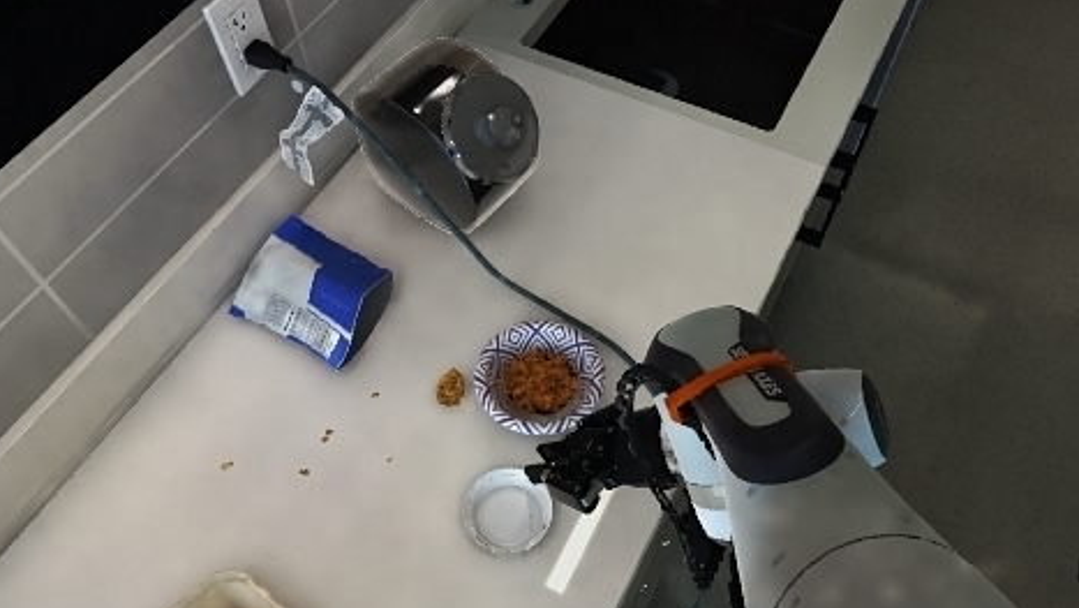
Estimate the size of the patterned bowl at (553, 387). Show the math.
Actual size ~ 14.8 cm
Opposite edges: (473, 376), (605, 376)
Size in pixels = 605 - 473 = 132 px
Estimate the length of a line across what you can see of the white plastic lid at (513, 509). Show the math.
Actual size ~ 9.2 cm
Opposite edges: (464, 509), (551, 509)
Size in pixels = 551 - 464 = 87 px
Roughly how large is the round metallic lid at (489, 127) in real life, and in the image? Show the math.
Actual size ~ 12.7 cm
Opposite edges: (489, 72), (489, 184)
Size in pixels = 184 - 72 = 112 px
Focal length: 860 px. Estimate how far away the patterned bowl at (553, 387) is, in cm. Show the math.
Depth = focal length * actual size / size in pixels = 860 * 14.8 / 132 = 96.4 cm
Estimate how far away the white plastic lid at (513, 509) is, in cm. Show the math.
Depth = focal length * actual size / size in pixels = 860 * 9.2 / 87 = 90.9 cm
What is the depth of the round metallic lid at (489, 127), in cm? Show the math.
Depth = focal length * actual size / size in pixels = 860 * 12.7 / 112 = 97.5 cm
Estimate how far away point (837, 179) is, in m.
2.319
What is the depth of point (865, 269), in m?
2.160
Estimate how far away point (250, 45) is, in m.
0.931
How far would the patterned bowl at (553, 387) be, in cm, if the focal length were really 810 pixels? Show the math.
Depth = focal length * actual size / size in pixels = 810 * 14.8 / 132 = 90.8 cm
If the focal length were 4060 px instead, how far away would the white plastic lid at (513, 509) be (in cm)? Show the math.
Depth = focal length * actual size / size in pixels = 4060 * 9.2 / 87 = 429.3 cm
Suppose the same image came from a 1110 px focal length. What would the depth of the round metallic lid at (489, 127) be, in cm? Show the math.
Depth = focal length * actual size / size in pixels = 1110 * 12.7 / 112 = 125.9 cm
